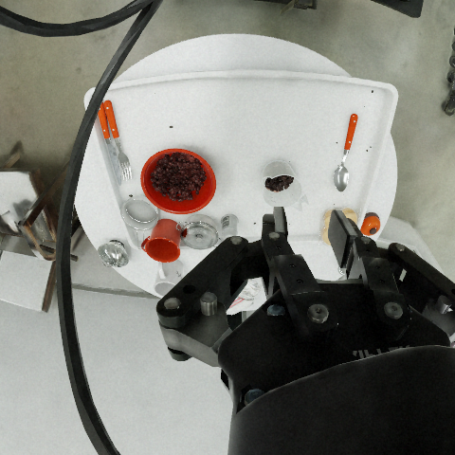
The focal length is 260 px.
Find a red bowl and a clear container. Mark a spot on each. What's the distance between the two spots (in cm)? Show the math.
Red bowl: pixel (192, 205), depth ≈ 57.8 cm
Clear container: pixel (274, 199), depth ≈ 56.7 cm
Offset across the image ≈ 18.4 cm
Depth offset = 57.8 − 56.7 = 1.1 cm
Distance = √(offset across the image² + depth offset²) = √(18.4² + 1.1²) = 18.4 cm
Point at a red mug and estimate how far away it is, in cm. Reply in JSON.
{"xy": [161, 252], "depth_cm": 65.5}
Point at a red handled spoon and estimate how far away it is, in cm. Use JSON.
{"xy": [339, 184], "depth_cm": 60.2}
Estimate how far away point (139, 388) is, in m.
0.84
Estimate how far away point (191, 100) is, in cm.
46.0
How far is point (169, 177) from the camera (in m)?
0.55
